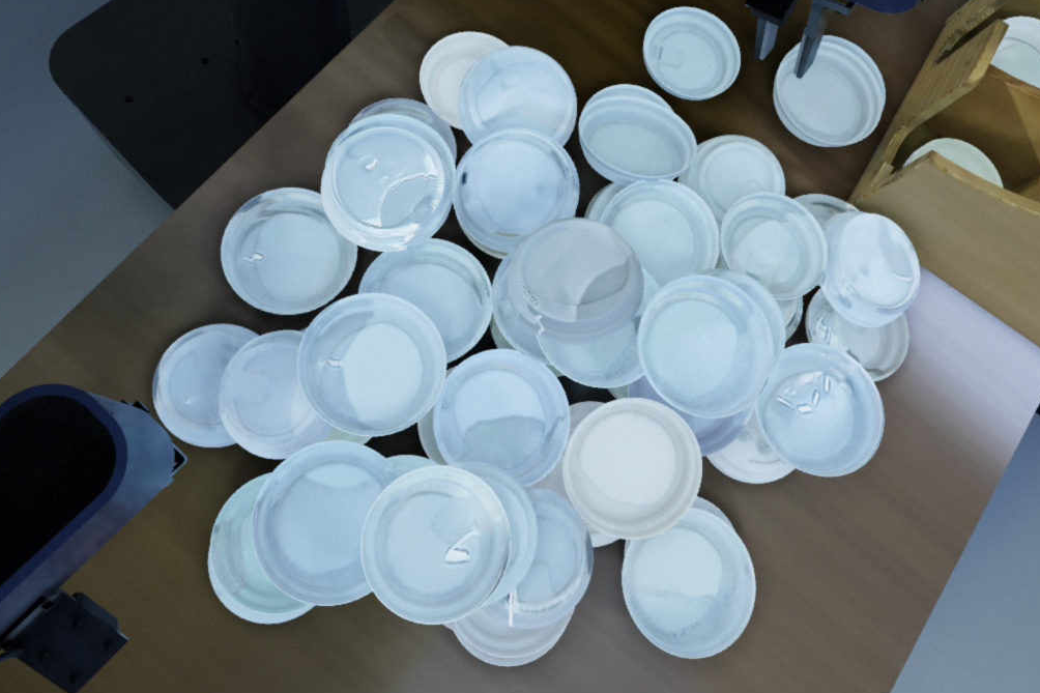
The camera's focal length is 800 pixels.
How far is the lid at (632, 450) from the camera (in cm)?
50.7
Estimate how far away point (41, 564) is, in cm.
25.9
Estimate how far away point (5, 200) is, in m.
1.551
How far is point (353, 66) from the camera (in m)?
0.611
